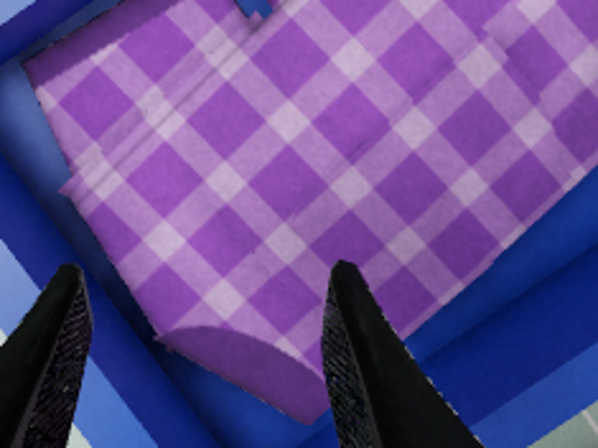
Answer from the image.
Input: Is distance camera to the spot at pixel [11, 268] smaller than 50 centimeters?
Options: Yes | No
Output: Yes
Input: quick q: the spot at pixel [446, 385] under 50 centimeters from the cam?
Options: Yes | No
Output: Yes
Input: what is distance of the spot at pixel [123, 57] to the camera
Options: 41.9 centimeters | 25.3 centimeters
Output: 25.3 centimeters
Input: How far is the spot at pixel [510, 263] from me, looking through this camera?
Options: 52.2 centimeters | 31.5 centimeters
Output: 31.5 centimeters
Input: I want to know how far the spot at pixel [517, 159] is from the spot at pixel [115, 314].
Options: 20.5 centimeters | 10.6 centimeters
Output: 20.5 centimeters
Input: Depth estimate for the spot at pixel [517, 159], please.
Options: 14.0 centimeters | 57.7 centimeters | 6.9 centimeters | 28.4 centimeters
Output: 28.4 centimeters
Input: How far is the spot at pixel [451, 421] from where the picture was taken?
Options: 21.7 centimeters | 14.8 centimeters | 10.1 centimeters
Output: 10.1 centimeters
